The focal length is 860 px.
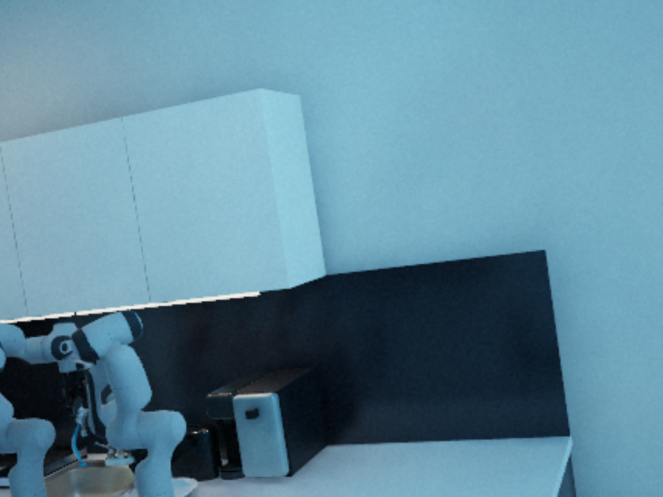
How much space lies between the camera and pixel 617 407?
2.992 metres

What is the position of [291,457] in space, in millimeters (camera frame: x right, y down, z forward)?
(-141, 730, 3023)

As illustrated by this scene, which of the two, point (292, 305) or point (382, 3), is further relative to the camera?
point (292, 305)

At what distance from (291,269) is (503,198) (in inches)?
31.15

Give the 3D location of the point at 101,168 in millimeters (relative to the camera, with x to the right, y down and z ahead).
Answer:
(-857, -298, 3214)

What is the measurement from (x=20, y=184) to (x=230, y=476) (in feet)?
4.544

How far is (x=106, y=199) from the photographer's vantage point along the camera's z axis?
10.563 ft

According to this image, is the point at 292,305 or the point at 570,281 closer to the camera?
the point at 570,281

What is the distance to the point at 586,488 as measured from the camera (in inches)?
120.29

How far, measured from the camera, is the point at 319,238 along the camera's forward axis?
10.830ft

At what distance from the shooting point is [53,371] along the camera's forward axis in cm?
379.0

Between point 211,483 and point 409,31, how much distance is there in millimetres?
1767

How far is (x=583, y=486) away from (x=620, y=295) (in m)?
0.694

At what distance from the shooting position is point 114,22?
3544mm

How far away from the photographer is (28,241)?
132.41 inches

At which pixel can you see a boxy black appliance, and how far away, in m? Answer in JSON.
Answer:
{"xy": [288, 401], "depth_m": 3.053}

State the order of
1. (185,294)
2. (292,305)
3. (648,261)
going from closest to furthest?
1. (648,261)
2. (185,294)
3. (292,305)

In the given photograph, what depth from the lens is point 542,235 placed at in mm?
3025
